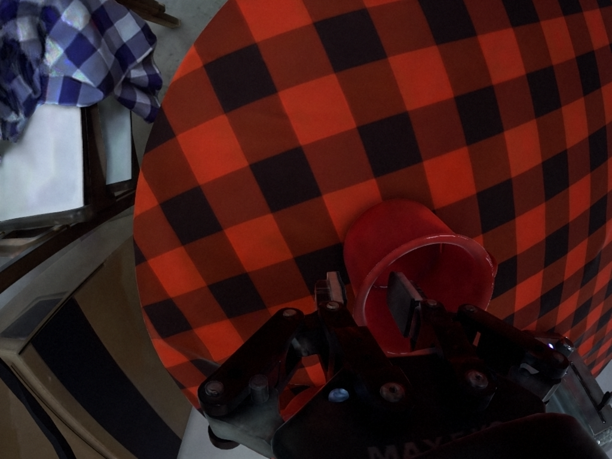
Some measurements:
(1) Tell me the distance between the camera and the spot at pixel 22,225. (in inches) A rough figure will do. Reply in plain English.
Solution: Looks like 16 inches.
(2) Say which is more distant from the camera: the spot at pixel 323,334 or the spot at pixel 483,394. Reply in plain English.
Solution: The spot at pixel 323,334 is deeper.
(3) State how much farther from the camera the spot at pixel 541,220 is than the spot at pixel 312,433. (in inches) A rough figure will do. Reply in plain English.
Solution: My estimate is 6 inches.
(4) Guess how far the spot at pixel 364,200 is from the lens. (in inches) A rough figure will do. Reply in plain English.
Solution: Roughly 9 inches.
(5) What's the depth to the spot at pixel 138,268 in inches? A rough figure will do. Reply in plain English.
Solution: Roughly 9 inches from the viewpoint.
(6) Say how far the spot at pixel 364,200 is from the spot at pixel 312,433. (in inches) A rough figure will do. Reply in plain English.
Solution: I get 7 inches.
